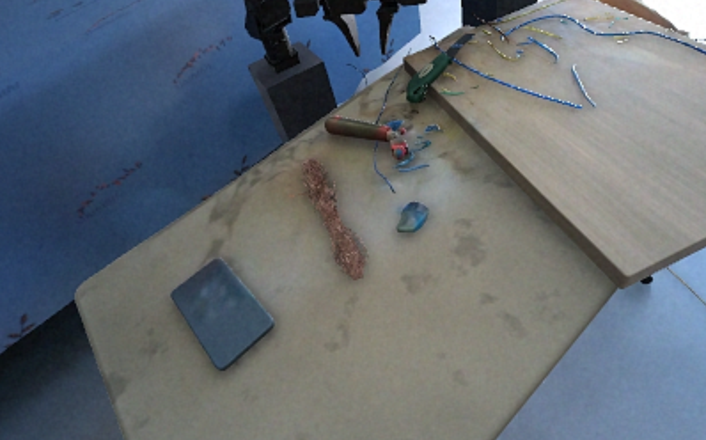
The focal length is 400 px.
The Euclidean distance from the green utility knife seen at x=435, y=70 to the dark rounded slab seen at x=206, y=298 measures 537 mm.
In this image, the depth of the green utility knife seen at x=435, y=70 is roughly 711 mm.
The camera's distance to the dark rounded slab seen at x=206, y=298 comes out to 547 mm.
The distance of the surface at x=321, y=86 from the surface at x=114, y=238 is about 614 mm.
